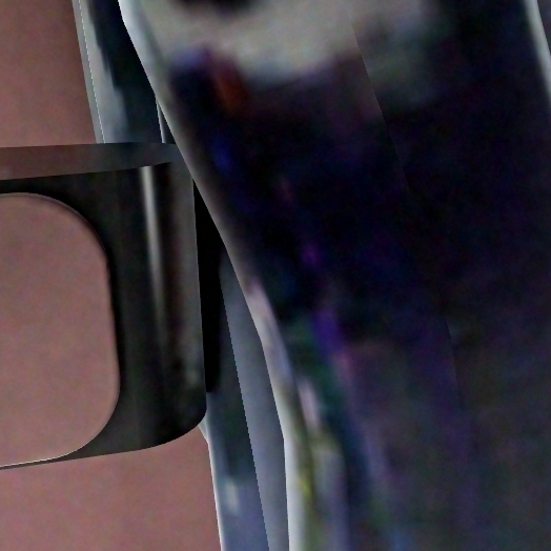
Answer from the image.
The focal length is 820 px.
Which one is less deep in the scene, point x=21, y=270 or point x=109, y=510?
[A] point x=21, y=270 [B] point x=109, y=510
A
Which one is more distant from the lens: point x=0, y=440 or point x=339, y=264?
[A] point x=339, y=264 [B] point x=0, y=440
B
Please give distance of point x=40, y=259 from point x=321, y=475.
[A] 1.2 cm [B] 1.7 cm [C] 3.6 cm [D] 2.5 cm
C
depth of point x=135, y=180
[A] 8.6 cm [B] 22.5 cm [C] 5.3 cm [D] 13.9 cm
A
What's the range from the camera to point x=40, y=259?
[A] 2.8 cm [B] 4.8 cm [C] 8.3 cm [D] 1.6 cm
C
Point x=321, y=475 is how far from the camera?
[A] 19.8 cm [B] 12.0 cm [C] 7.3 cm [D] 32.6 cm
C
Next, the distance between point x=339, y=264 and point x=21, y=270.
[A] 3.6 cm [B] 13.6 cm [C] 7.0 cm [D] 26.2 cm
A
